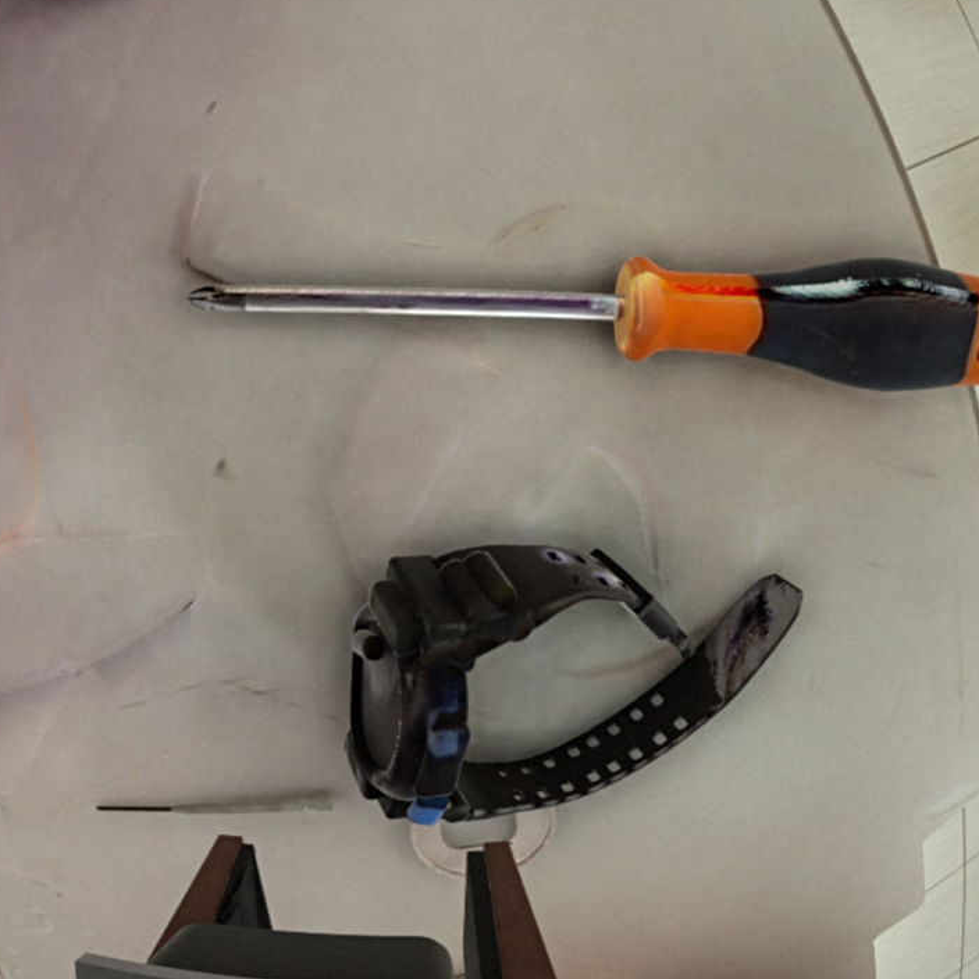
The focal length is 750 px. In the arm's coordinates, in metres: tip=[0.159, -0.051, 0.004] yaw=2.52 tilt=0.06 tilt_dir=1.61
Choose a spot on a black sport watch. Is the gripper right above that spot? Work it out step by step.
Black sport watch: pixel (490, 588)
Going straight down, the gripper lands at: (367, 796)
Error right in the image ≈ 0.024 m
Error up in the image ≈ 0.050 m
Image right, in the arm's axes = (cos(yaw), sin(yaw)) = (cos(2.52), sin(2.52)) = (-0.813, 0.582)
Image up, in the arm's axes = (-sin(yaw), cos(yaw)) = (-0.582, -0.813)
Move = error right × image right + error up × image up = 0.024 × (-0.813, 0.582) + 0.050 × (-0.582, -0.813) = (-0.049, -0.027) m
New position = tip + move = (0.159, -0.051) + (-0.049, -0.027) = (0.110, -0.078) m
Distance to move = √((-0.049)² + (-0.027)²) = 0.056 m
Lined up (within 0.02 m)? 0.056 ≥ 0.02, so no
